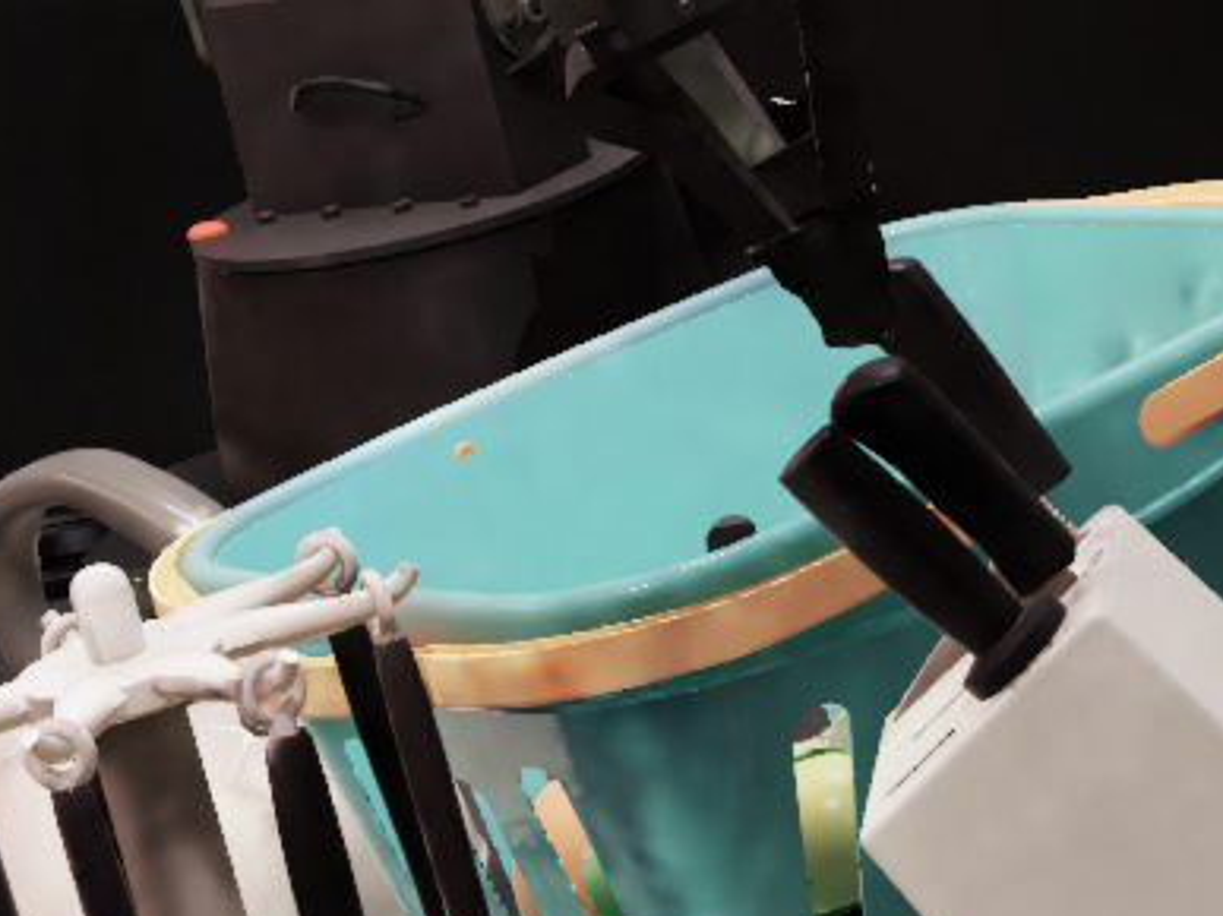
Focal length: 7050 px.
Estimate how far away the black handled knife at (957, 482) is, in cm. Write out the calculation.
Real span ~ 1.5 cm
Edge pixels: (935, 505), (991, 448)
Span in the image = sqrt((991 - 935)**2 + (505 - 448)**2) = 80 px
Depth = focal length * real span / span in the image = 7050 * 1.5 / 80 = 132.2 cm
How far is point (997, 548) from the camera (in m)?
1.291
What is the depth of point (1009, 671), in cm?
127.2
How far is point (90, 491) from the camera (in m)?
1.605
